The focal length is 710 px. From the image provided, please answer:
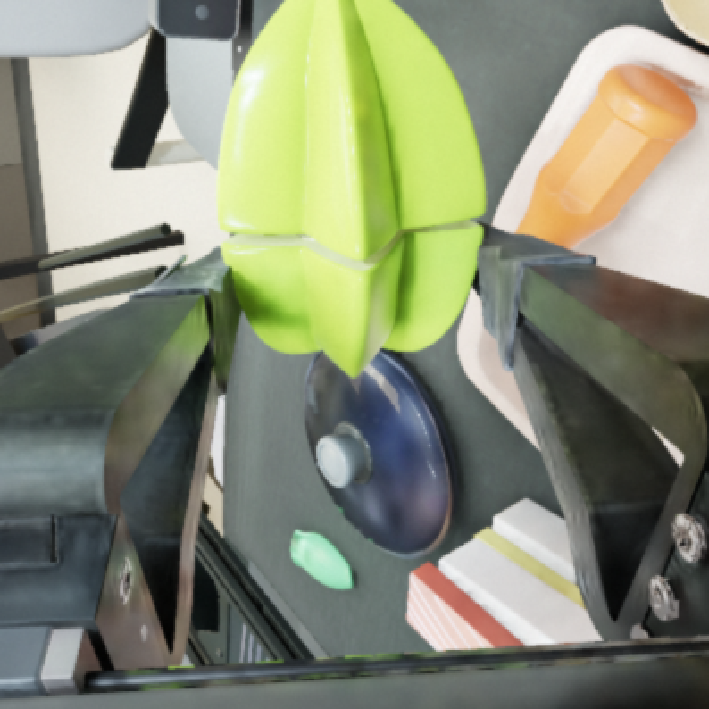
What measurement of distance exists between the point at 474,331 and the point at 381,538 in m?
0.143

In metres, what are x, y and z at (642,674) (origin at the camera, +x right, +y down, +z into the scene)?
(0.025, 0.027, 0.065)

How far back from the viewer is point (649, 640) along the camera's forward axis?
0.230 feet

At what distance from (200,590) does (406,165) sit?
0.792 m

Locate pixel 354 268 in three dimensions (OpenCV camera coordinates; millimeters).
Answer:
(0, -15, 121)

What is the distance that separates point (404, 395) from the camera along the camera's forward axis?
338mm

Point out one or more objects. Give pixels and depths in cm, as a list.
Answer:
- starfruit (316, 109): 11.6 cm
- toy sauce bottle (588, 186): 21.4 cm
- green vegetable (334, 565): 44.7 cm

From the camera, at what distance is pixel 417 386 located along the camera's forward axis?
336 mm

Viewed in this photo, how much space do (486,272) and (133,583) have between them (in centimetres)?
8.6

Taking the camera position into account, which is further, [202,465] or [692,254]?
[692,254]

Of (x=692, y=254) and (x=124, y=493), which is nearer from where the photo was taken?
(x=124, y=493)

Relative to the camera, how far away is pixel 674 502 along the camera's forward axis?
0.086 m

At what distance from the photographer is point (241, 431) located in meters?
0.519

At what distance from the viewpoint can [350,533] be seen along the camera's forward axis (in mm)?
434

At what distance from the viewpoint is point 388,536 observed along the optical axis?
1.228 feet

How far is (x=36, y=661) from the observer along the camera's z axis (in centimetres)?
6.5

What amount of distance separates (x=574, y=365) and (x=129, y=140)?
1.272 metres

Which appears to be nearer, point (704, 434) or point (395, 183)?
point (704, 434)
